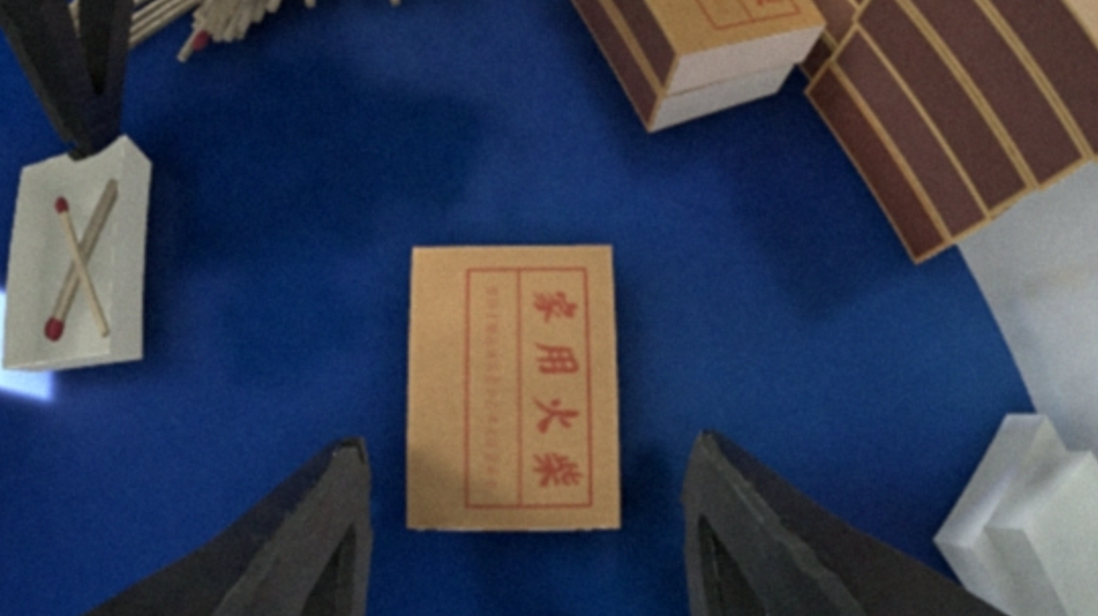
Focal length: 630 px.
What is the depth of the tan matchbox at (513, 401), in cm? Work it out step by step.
Physical size: about 4.9 cm
Edge pixels: (513, 246), (513, 530)
Size in the image = 530 - 246 = 284 px
Distance from the camera = focal length * physical size / size in the image = 630 * 4.9 / 284 = 10.9 cm
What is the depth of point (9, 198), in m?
0.14
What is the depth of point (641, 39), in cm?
11.9
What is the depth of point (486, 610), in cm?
11.2
